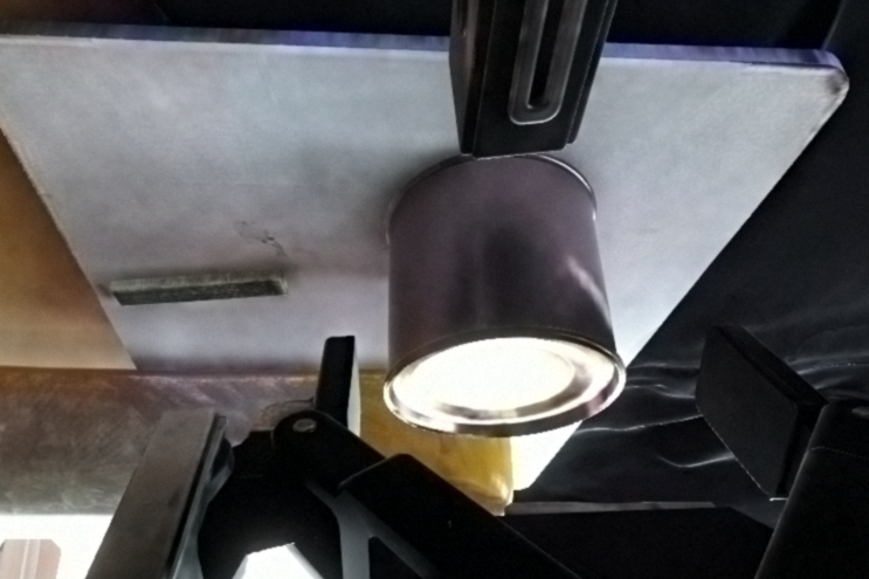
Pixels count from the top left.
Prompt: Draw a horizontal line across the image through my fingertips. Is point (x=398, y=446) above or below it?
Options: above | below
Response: below

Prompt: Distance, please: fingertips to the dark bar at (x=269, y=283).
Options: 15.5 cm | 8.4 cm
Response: 8.4 cm

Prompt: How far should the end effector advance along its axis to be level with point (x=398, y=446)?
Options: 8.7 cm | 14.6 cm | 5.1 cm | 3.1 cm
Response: 5.1 cm

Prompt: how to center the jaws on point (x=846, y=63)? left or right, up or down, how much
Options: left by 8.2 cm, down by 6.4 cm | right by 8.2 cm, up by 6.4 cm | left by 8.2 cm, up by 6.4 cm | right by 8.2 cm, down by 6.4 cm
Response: right by 8.2 cm, up by 6.4 cm

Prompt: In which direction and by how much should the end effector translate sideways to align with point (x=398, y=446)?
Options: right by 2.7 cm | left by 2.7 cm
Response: left by 2.7 cm

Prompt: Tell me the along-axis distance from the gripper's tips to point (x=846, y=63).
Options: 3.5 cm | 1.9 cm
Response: 3.5 cm

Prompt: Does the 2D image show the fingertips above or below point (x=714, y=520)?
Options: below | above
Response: above

